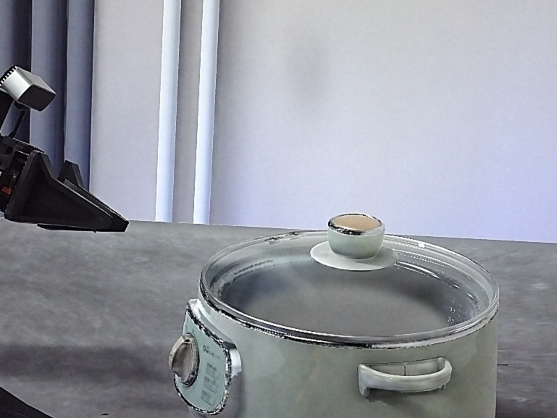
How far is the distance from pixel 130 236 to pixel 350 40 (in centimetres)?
75.9

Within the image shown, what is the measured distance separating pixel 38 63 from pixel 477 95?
0.579 m

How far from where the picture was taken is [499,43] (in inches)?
115.55

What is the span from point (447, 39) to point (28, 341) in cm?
110.1

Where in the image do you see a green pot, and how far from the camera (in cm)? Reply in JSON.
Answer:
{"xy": [354, 407], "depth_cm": 167.5}

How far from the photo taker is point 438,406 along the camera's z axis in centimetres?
169.7

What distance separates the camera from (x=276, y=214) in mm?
3009

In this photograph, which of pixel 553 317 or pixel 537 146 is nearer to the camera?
pixel 553 317

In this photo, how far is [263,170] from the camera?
2.989 m

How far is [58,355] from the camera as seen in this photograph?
6.424ft

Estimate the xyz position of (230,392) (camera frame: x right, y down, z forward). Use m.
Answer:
(-0.036, 0.140, 1.702)

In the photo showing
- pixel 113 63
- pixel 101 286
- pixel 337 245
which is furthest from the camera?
pixel 113 63

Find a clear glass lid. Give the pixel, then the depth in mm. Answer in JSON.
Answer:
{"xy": [316, 267], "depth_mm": 1740}

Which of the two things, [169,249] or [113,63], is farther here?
[113,63]

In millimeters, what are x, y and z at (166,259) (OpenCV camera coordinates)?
(-110, 50, 2200)

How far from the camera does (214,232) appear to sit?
2.282m

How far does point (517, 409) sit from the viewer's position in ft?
6.230

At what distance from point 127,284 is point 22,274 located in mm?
102

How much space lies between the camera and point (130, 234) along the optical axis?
2264 mm
